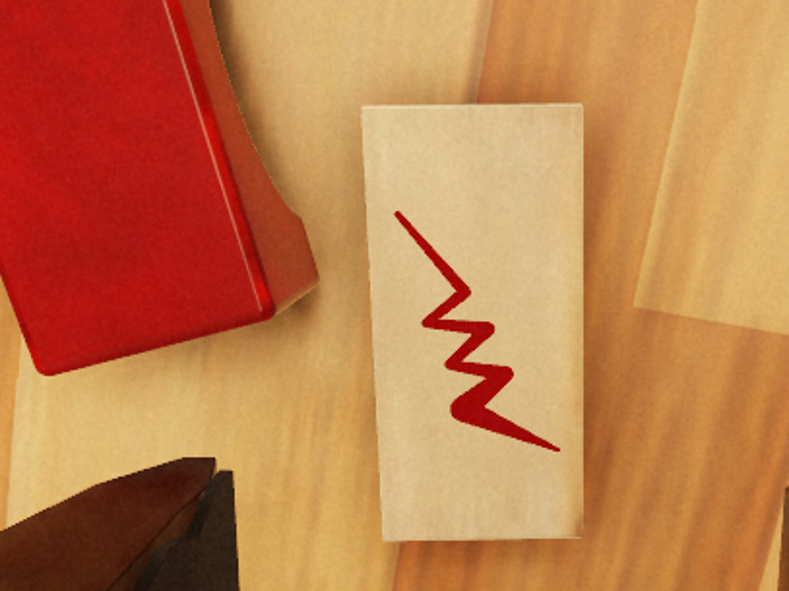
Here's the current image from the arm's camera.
Question: Longest side of the wooden block at (501,431) — how long? Answer in millimetres. Reply in plain English.
Answer: Best guess, 59 mm.

Question: the wooden block at (501,431), width
Answer in millimetres. Reply in plain English.
Answer: I'd put it at 28 mm.

Question: Which of these is closer to the viewer: the wooden block at (501,431) or the red arch block at (130,186)? Reply in plain English.
Answer: That's the red arch block.

